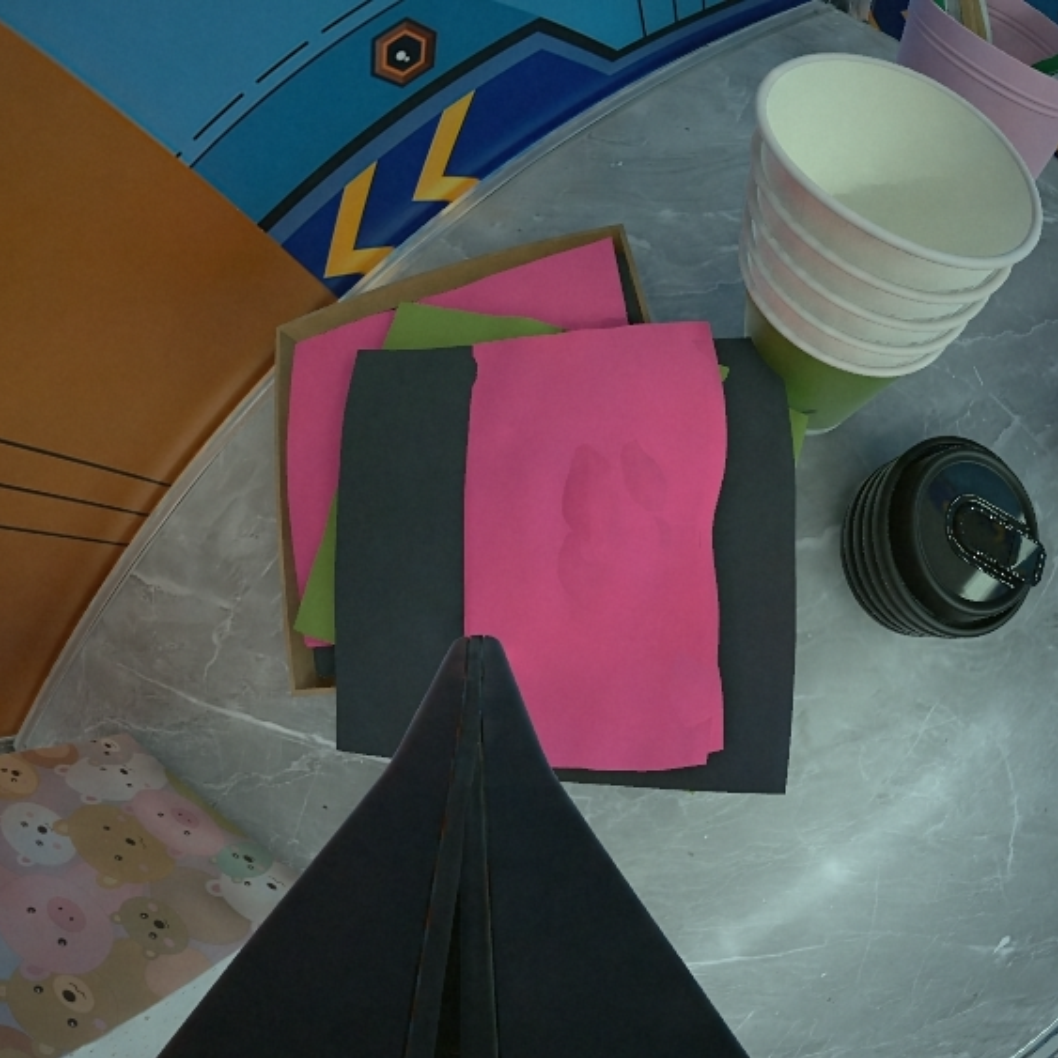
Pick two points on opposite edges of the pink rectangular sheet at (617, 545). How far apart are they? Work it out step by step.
Real size ≈ 9.8 cm
Edge pixels: (464, 545), (712, 545)
Size in pixels = 712 - 464 = 248 px
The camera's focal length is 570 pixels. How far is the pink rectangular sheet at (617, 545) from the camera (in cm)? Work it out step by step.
Depth = focal length × real size / size in pixels = 570 × 9.8 / 248 = 22.5 cm
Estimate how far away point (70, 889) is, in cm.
20.6
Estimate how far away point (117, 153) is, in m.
0.17
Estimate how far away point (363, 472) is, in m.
0.25
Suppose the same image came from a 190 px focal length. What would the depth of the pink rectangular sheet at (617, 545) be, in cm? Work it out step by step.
Depth = focal length × real size / size in pixels = 190 × 9.8 / 248 = 7.5 cm
